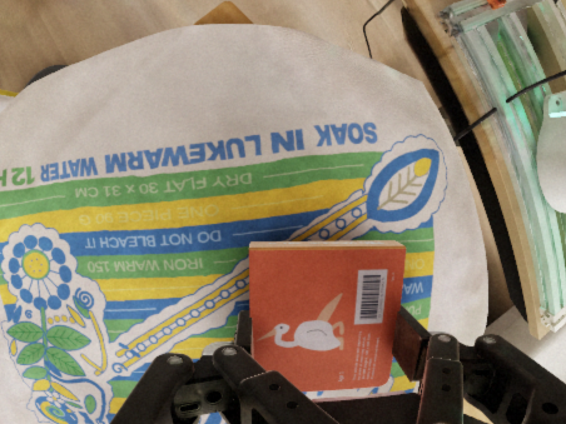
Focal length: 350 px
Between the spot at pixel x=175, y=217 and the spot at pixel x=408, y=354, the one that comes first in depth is the spot at pixel x=408, y=354.
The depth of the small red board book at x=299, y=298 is 14 cm.
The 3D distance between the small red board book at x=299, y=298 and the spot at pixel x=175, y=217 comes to 7 cm.
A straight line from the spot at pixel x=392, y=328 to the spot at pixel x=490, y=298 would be 146 cm long.
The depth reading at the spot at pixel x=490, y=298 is 129 cm.
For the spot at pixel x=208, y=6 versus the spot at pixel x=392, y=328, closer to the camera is the spot at pixel x=392, y=328.
